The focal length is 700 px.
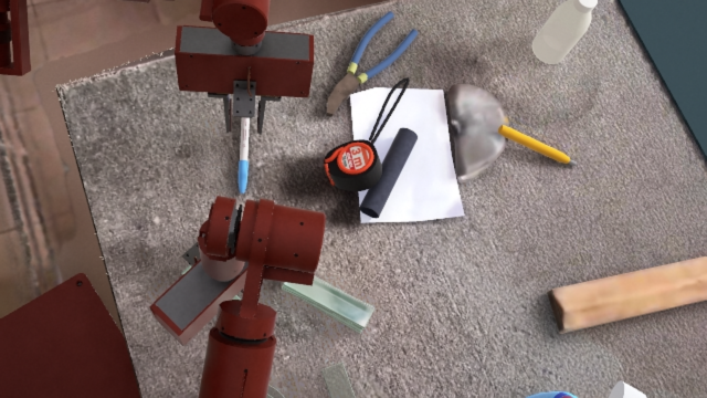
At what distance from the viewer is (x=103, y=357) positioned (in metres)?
1.366

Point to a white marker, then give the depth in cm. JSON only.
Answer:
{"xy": [243, 177], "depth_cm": 98.0}

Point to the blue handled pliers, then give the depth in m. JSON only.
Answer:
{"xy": [349, 83], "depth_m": 1.057}

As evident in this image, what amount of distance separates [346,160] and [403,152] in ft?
0.300

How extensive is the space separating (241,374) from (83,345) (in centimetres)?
89.9

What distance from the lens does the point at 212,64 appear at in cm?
83.2

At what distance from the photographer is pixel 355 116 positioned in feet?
3.443

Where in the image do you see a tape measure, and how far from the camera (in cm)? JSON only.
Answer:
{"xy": [350, 170], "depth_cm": 96.2}

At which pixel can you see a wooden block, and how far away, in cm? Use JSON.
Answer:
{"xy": [646, 283], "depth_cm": 101.4}

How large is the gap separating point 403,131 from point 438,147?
0.219ft

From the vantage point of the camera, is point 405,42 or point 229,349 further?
point 405,42

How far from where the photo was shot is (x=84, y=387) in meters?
1.342

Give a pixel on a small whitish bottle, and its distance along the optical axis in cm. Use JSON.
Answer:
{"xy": [558, 24], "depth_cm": 105.4}

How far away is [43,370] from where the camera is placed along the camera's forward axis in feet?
4.400

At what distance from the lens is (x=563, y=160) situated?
3.515 feet

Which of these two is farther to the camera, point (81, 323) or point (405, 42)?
point (81, 323)

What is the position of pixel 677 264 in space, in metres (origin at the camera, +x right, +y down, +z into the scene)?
(0.479, 0.097, 1.032)

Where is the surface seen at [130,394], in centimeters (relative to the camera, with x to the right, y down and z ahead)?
(-43.0, 37.7, 135.1)

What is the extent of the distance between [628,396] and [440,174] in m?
0.438

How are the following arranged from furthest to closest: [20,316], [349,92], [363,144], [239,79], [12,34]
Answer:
1. [20,316]
2. [349,92]
3. [363,144]
4. [239,79]
5. [12,34]

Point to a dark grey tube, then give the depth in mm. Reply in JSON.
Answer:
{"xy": [400, 153], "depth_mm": 1008}

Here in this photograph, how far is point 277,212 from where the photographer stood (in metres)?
0.590

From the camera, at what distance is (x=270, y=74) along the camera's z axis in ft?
2.800
